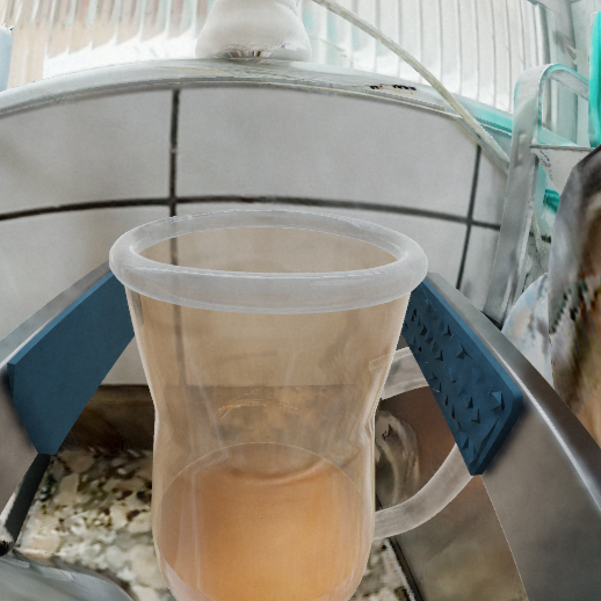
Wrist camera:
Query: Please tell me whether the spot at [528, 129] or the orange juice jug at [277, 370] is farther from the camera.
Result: The spot at [528, 129] lies farther out.
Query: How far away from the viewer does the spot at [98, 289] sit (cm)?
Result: The spot at [98, 289] sits about 6.8 cm away.
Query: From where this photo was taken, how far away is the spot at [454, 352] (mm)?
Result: Roughly 66 mm from the viewpoint.
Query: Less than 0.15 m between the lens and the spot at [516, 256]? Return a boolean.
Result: False
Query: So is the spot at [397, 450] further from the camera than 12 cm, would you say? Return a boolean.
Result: True
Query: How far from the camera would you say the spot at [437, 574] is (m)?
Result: The camera is 0.132 m from the spot at [437, 574].
